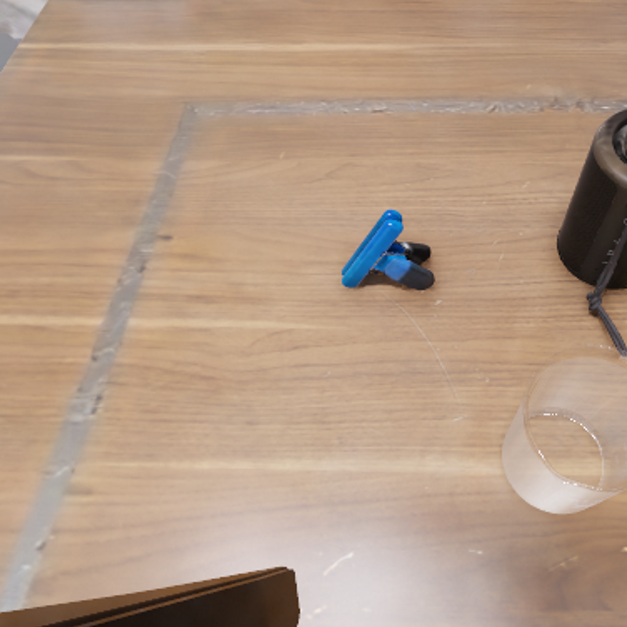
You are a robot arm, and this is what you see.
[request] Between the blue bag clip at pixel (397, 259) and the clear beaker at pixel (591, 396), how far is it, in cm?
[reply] Roughly 16.3 cm.
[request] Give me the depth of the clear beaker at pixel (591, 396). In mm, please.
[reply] I'd say 245 mm.
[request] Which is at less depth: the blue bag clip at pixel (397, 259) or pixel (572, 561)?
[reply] I'd say pixel (572, 561).
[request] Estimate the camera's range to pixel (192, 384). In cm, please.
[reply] Somewhere near 36.3 cm.
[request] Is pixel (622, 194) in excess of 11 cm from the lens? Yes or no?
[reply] Yes
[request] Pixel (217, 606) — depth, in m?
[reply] Roughly 0.054 m from the viewpoint.
